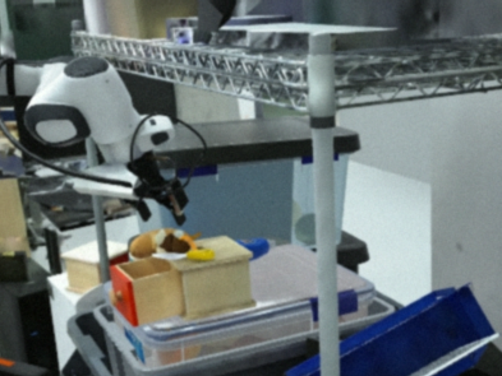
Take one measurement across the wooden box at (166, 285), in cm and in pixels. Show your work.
Physical size ≈ 26.3 cm
Endpoints: (110, 297), (248, 269)
Size in the image = √((248 − 110)² + (297 − 269)²) = 141 px
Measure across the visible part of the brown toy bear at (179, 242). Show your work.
Physical size ≈ 6.5 cm
Endpoints: (161, 244), (194, 242)
Size in the image = √((194 − 161)² + (244 − 242)²) = 33 px
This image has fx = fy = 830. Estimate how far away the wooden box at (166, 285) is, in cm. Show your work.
Distance = focal length × physical size / size in the image = 830 × 26.3 / 141 = 154.8 cm
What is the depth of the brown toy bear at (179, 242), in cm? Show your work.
Distance = focal length × physical size / size in the image = 830 × 6.5 / 33 = 163.5 cm
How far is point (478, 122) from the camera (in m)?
2.445
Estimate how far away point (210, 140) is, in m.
2.017
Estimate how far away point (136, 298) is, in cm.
150.8
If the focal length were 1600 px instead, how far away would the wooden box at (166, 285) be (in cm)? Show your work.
Distance = focal length × physical size / size in the image = 1600 × 26.3 / 141 = 298.4 cm
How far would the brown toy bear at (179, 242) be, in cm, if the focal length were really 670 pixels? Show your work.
Distance = focal length × physical size / size in the image = 670 × 6.5 / 33 = 132.0 cm
